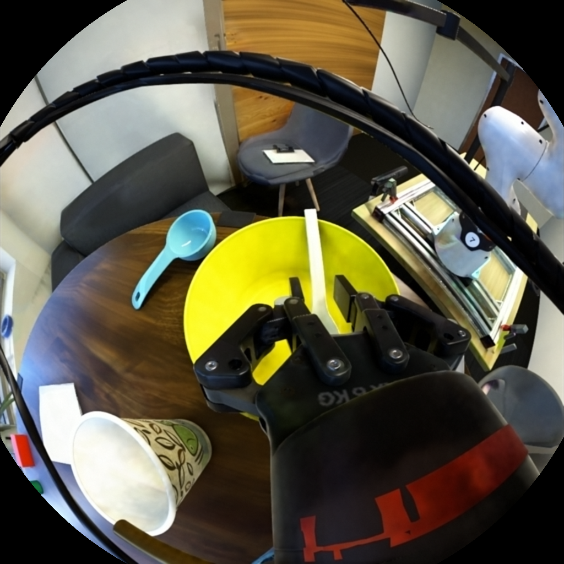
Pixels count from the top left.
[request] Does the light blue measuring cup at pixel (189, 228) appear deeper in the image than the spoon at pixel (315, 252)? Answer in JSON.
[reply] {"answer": true}
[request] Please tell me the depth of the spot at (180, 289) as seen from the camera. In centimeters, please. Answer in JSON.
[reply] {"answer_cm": 24.4}
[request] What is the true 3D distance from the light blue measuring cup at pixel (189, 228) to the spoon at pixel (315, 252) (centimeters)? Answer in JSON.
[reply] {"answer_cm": 17.0}
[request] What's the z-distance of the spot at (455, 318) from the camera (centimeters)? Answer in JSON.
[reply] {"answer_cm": 43.8}
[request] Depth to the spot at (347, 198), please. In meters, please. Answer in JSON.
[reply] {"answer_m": 1.766}
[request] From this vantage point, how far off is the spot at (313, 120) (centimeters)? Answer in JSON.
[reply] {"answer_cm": 133.1}
